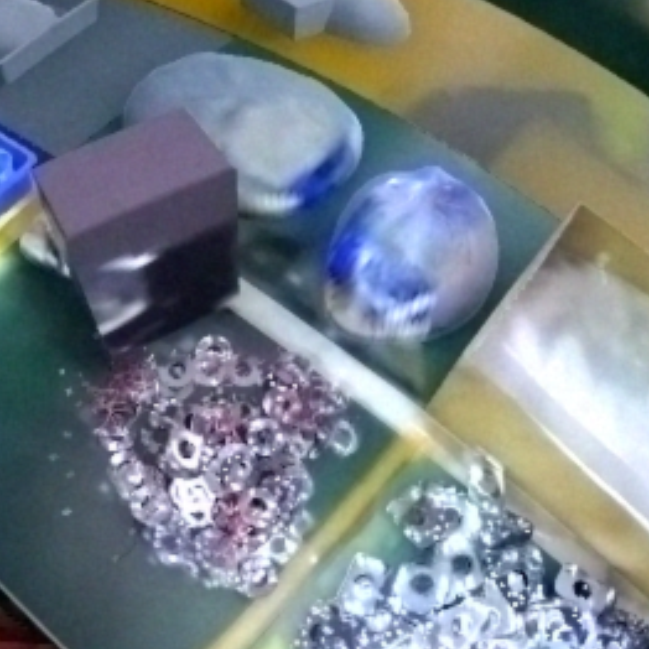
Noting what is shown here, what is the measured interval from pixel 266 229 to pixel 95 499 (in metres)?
0.387

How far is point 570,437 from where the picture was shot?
0.629 m

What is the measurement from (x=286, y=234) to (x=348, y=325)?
0.160 m

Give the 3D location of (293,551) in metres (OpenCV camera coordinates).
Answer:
(-0.028, 0.218, 0.594)

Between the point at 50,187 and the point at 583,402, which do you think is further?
the point at 583,402

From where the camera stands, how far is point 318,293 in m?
0.758

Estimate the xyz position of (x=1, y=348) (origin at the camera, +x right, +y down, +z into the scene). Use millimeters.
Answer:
(-369, 16, 679)

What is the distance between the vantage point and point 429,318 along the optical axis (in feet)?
2.318

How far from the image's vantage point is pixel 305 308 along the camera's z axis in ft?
2.447

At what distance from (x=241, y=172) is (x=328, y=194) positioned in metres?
0.122

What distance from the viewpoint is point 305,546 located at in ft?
1.979

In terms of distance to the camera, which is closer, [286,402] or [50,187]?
[50,187]

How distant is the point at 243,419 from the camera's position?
0.656 metres

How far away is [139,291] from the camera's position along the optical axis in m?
0.606

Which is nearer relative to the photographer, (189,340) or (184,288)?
(184,288)

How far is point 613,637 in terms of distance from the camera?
563 mm

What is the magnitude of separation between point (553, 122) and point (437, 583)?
2.466ft

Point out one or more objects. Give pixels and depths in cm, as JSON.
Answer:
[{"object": "dark rectangular box", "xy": [115, 231], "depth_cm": 52.0}]
